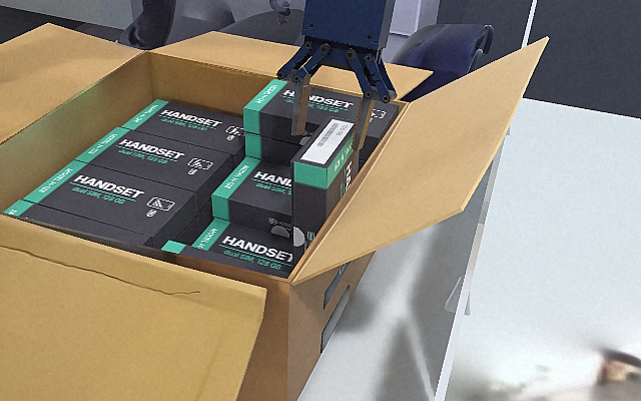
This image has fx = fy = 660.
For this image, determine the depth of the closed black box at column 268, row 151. It's roughly 95.4 cm from the lens.
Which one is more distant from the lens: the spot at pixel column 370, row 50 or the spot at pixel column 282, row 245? It's the spot at pixel column 282, row 245.
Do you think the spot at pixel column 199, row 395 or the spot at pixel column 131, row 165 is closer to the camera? The spot at pixel column 199, row 395 sits closer.
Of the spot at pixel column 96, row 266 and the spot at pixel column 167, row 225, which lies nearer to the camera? That's the spot at pixel column 96, row 266.
